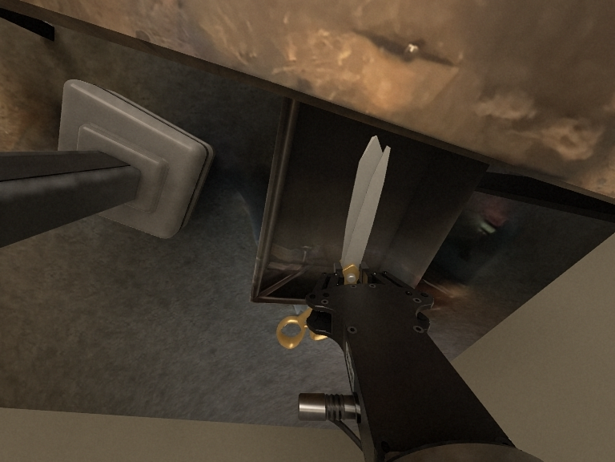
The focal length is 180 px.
[request] I'd like to know the distance between the spot at x=410, y=435 and the large shears at x=370, y=168. Answer in centimeters. Leave out the unit.
[reply] 14.9
[request] Could you figure out which of the large shears at x=370, y=168 and the spot at x=6, y=234 is farther away?
[reply] spot at x=6, y=234
[request] Would you say the spot at x=311, y=200 sits under 18 cm away from the camera? Reply YES or NO.
[reply] NO.
[request] At what distance from the camera does the spot at x=510, y=183 appear, in centimeters? Leave out the unit.
[reply] 56.3
[request] What's the z-distance of the spot at x=428, y=372 from the camera, in centimeters? Leave out the unit.
[reply] 7.5
[request] Let me know the depth of the spot at x=410, y=435. Answer in centimeters. Leave out the unit.
[reply] 5.6
